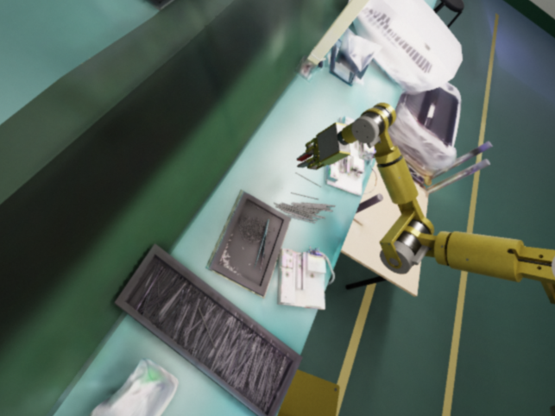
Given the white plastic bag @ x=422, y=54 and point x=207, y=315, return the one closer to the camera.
Pretty sure it's point x=207, y=315.

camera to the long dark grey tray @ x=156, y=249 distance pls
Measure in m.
Estimated at 0.946 metres.

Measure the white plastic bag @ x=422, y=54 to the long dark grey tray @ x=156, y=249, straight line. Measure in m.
Straight line: 1.445 metres.

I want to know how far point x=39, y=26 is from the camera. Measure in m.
Its depth is about 0.991 metres.

